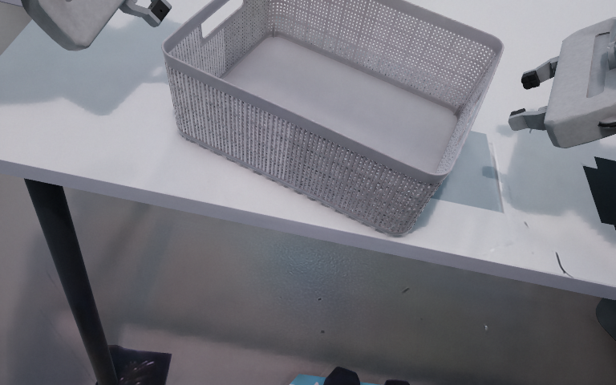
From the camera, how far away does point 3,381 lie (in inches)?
46.01

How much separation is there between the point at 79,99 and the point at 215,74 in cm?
17.4

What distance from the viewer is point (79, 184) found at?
61.9 centimetres

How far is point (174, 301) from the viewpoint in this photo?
4.441ft

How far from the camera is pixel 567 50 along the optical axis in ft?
2.082

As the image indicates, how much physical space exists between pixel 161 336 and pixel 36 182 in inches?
28.53

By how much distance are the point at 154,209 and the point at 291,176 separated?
99.2cm

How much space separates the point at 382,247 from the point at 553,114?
231mm

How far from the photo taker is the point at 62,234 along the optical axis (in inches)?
29.39

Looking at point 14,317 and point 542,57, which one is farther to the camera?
point 14,317

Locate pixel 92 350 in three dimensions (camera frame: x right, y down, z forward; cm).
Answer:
(-40.5, 29.6, 102.4)

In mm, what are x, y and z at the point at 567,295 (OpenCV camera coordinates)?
(748, 297, 1570)

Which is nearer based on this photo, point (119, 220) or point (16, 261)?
point (16, 261)

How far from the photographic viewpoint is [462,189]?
2.282 ft

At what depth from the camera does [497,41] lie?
2.312 feet

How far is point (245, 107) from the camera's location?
1.875ft

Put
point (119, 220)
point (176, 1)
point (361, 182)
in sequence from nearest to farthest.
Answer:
point (361, 182)
point (176, 1)
point (119, 220)

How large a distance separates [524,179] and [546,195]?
0.114 ft

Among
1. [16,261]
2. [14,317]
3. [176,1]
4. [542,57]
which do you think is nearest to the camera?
[176,1]

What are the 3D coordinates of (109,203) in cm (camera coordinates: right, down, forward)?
(-55.2, 3.0, 151.3)

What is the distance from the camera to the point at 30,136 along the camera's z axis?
63.3cm

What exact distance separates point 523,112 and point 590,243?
0.666 ft

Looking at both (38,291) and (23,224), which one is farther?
(23,224)
